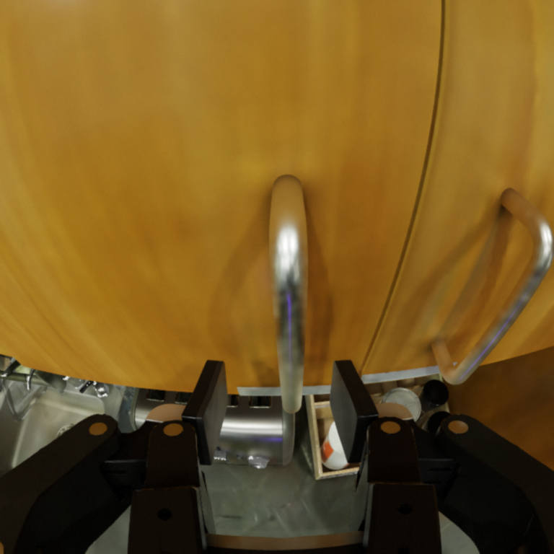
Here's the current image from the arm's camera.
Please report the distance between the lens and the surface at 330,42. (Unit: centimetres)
5.1
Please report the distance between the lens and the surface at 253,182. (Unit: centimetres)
7.8
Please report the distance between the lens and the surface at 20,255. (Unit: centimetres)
9.4
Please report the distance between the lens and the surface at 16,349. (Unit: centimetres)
16.1
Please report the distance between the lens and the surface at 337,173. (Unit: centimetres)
7.6
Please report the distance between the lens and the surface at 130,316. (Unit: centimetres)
12.1
